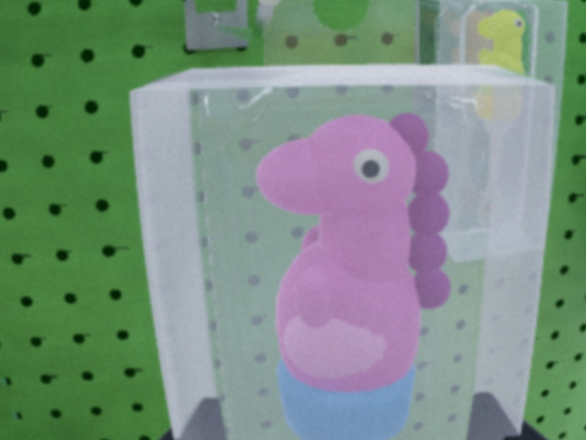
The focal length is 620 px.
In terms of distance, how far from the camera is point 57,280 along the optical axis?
0.311 metres

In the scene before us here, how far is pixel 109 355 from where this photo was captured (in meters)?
0.331

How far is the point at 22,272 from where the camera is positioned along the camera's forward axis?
12.02 inches

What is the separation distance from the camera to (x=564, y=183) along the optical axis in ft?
1.155

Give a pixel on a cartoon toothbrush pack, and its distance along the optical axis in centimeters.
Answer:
(353, 280), 7.5 centimeters

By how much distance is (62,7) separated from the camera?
266mm

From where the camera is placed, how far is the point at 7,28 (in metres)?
0.264

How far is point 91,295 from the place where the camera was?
317 millimetres
